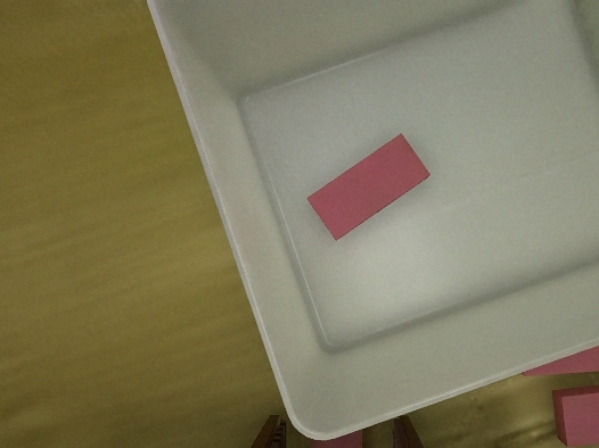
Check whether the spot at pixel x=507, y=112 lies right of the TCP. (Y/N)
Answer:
Y
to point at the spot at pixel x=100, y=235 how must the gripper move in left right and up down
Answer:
Left: 3.9 inches, then up: 3.2 inches
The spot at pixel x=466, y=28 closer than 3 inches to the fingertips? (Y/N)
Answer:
N
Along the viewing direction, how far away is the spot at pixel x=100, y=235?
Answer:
6.1 inches
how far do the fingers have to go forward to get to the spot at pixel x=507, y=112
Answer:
0.4 inches
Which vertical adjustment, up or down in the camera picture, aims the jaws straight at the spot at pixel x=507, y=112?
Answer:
Up
